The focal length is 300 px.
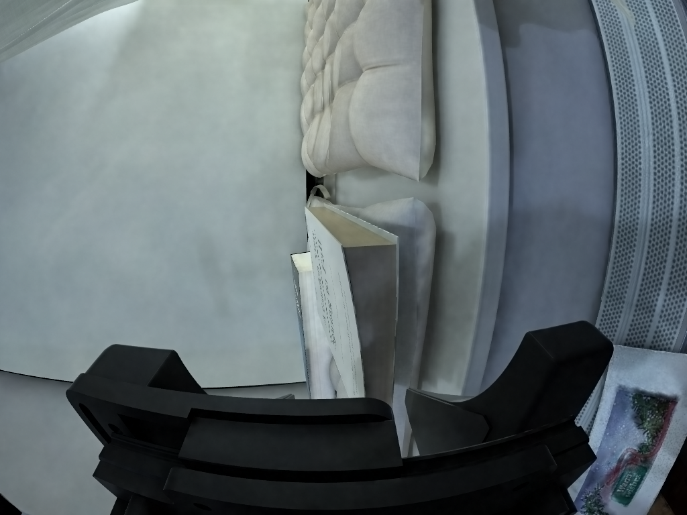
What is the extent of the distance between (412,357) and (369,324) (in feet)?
0.368

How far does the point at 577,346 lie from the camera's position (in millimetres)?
42

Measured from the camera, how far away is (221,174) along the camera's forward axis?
0.544 m

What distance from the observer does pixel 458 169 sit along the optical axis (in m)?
0.197

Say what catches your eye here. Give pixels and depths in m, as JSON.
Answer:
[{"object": "thick book", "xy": [365, 320], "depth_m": 0.151}, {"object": "tufted cushion", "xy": [380, 99], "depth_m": 0.200}]

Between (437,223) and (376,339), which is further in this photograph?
(437,223)

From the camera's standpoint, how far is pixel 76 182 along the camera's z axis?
45.6cm

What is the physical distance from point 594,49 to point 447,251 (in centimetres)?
29.4

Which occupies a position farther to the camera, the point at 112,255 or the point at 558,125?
the point at 112,255

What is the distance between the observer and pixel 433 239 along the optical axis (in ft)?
0.734

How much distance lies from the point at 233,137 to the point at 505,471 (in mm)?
621

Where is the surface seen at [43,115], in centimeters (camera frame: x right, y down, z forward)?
(-71.8, -34.2, 38.4)

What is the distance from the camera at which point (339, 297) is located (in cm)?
18.7

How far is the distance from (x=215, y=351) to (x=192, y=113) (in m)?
0.528

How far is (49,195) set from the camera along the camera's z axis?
1.440 ft

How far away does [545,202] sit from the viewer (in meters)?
0.195

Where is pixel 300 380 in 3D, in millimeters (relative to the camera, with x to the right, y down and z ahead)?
(-107, 309, 694)

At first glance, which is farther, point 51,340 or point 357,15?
point 51,340
